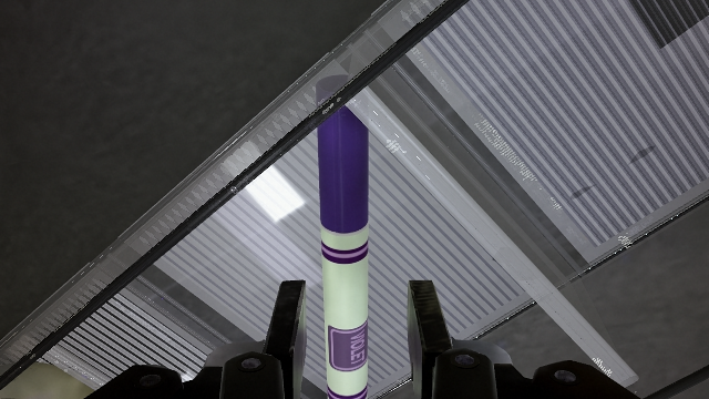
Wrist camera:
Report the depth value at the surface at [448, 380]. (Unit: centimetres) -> Approx. 12.1 cm.
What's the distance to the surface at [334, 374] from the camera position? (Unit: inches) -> Approx. 8.9 in.
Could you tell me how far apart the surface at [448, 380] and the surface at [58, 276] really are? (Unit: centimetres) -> Approx. 15.6 cm.
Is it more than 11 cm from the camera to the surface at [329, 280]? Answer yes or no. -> Yes.
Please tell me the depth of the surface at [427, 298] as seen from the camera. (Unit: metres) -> Approx. 0.159 m.
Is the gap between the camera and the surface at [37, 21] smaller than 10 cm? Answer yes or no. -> No.
